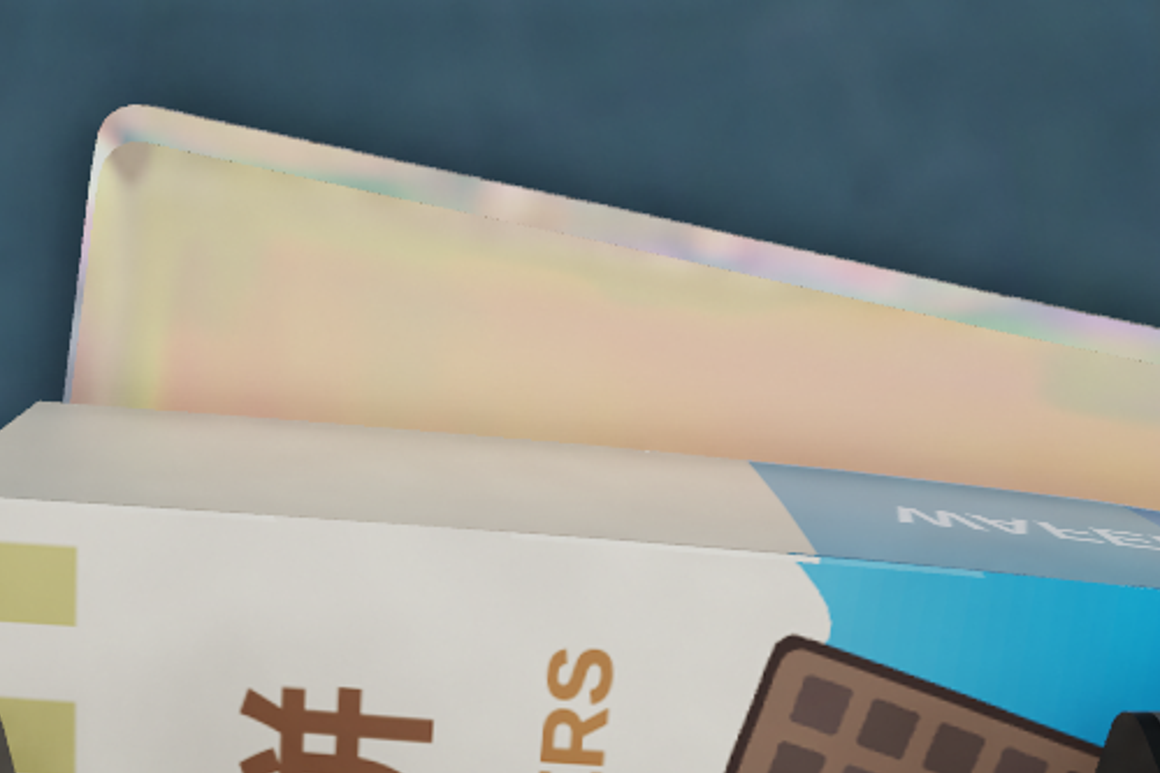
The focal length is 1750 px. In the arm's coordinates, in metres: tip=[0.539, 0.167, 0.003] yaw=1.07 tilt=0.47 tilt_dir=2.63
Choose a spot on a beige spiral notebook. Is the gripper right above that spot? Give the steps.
Beige spiral notebook: pixel (182, 323)
Going straight down, the gripper lands at: (539, 631)
Gap right in the picture: about -0.041 m
Gap up in the picture: about 0.024 m
Picture right, in the arm's axes = (cos(yaw), sin(yaw)) = (cos(1.07), sin(1.07)) = (0.480, 0.877)
Picture up, in the arm's axes = (-sin(yaw), cos(yaw)) = (-0.877, 0.480)
Move = gap right * picture right + gap up * picture up = -0.041 * (0.480, 0.877) + 0.024 * (-0.877, 0.480) = (-0.041, -0.024) m
New position = tip + move = (0.539, 0.167) + (-0.041, -0.024) = (0.498, 0.143) m
Distance to move = sqrt((-0.041)^2 + (-0.024)^2) = 0.048 m
Lined up (within 0.02 m)? 0.048 >= 0.02, so no
